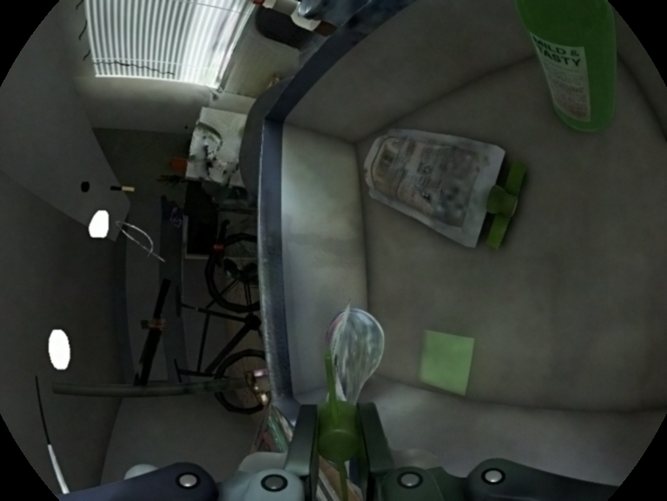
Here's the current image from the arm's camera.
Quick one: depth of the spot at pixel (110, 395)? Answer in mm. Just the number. 383
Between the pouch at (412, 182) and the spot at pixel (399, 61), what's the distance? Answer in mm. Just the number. 101
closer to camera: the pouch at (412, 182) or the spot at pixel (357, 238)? pouch at (412, 182)
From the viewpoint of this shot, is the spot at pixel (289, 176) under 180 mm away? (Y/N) N.
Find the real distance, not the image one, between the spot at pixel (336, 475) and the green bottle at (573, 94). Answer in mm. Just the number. 611
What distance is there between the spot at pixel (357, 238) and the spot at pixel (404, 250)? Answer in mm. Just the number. 57
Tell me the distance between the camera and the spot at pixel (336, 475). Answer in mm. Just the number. 366
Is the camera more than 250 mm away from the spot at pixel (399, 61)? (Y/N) N.
